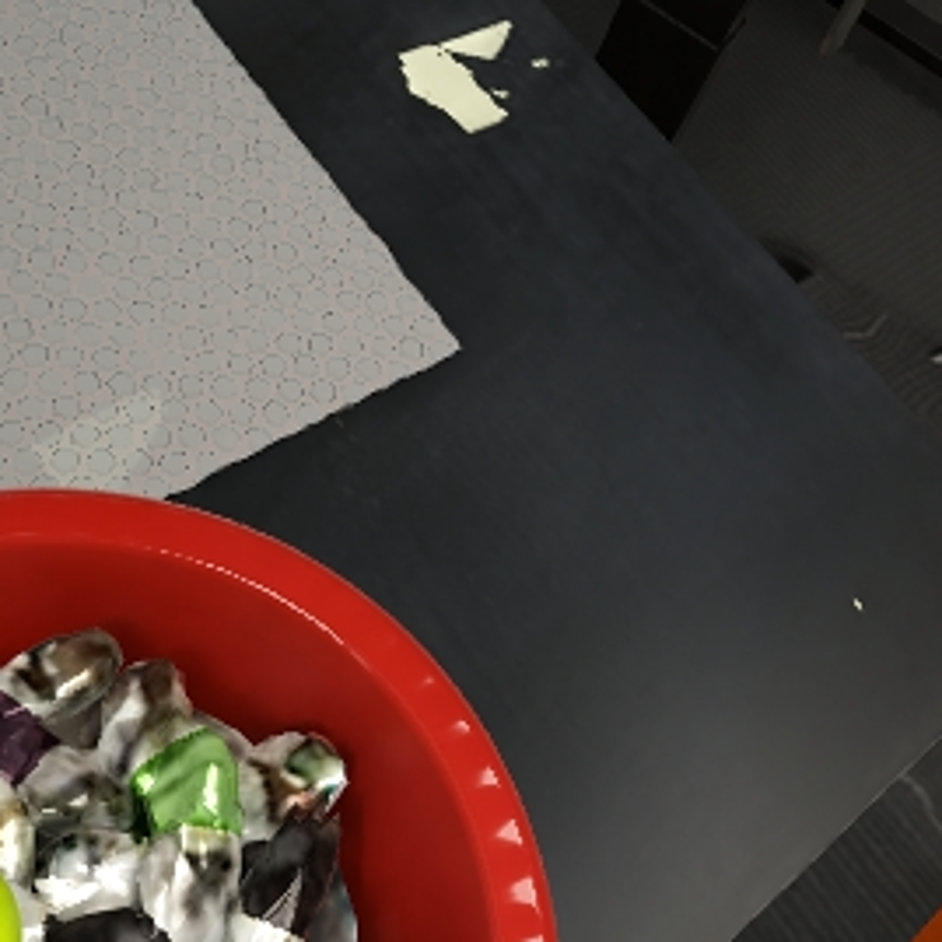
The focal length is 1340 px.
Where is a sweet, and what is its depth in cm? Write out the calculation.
Position in the image: (89, 793)
Opposite edges: (18, 795), (118, 785)
Size in the image = √((118 − 18)² + (795 − 785)²) = 100 px
Physical size ≈ 1.7 cm
Distance from the camera = focal length × physical size ÷ size in the image = 1340 × 1.7 ÷ 100 = 22.8 cm
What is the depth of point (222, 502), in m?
0.462
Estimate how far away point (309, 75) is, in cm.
57.3
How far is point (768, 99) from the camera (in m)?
1.807
